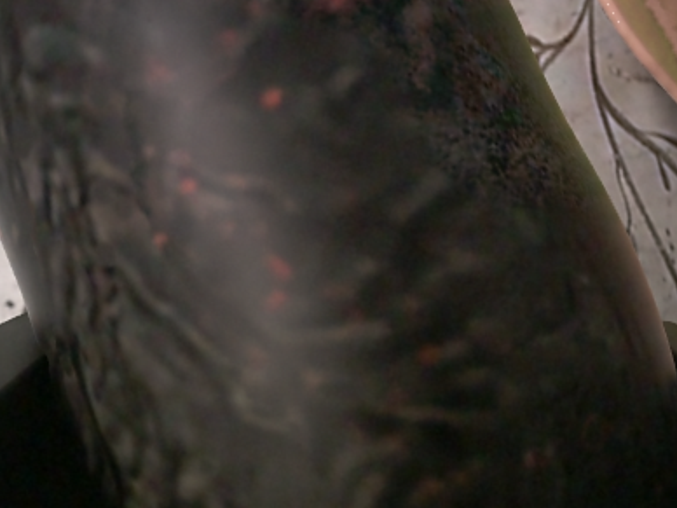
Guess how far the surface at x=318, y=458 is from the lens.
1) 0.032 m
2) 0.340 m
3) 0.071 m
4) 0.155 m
3)

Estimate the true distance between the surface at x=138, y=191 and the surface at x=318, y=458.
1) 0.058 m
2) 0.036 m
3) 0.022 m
3)

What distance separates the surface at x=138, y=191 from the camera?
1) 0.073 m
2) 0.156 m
1)

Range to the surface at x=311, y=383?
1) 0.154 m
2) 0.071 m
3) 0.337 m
2)

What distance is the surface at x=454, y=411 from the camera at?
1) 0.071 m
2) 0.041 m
1)

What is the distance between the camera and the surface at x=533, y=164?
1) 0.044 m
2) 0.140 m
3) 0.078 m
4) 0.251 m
3)

